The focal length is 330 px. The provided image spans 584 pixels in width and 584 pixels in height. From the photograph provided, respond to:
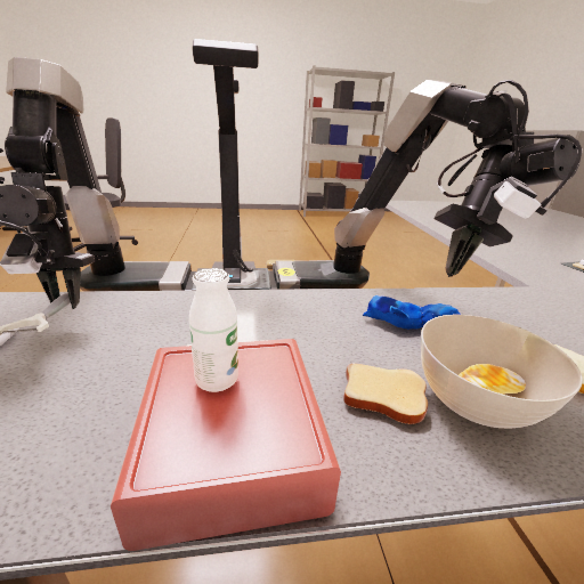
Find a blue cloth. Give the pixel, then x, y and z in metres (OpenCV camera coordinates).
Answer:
(395, 311), at (0.203, 0.039, 0.648)

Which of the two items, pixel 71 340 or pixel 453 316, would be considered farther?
pixel 71 340

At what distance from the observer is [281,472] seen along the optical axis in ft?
0.959

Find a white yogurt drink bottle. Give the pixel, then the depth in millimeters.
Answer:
(210, 318), 333 millimeters

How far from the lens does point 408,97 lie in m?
0.611

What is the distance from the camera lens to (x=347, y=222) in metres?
0.867

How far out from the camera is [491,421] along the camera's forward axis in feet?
1.341

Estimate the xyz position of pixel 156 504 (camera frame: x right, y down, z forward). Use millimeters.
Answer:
(-114, 179, 276)

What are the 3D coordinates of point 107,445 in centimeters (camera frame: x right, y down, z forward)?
(-22.3, 18.5, 39.8)

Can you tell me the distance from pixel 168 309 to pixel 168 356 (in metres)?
0.282

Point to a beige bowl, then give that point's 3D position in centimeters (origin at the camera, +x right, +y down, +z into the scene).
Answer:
(557, 372), at (36.7, 11.1, 45.5)

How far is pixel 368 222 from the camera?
0.836 metres

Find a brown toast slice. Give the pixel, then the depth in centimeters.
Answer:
(407, 390), 47.6 centimeters

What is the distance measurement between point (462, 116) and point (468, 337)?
35.9 centimetres

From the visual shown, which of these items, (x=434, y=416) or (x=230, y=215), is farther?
(x=230, y=215)

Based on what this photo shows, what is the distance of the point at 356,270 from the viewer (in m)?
0.949

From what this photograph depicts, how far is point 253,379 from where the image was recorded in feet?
1.330

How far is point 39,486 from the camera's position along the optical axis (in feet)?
1.146

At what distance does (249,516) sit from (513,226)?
1725 millimetres

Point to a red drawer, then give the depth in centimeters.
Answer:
[276,479], 29.2 centimeters

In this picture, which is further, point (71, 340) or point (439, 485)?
point (71, 340)

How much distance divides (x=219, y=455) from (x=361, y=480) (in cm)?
17.0
